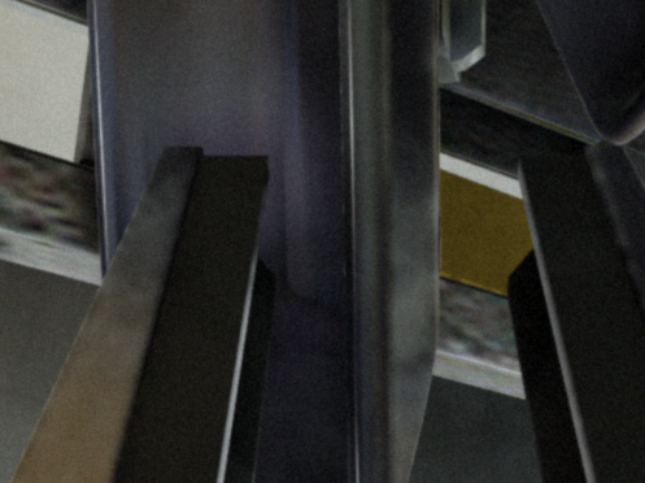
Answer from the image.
- How far is pixel column 427, row 423 displaced sideways from the gripper fingers?
- 0.9 inches right
- Relative to my gripper, is pixel column 486, row 291 on the left or the right?
- right
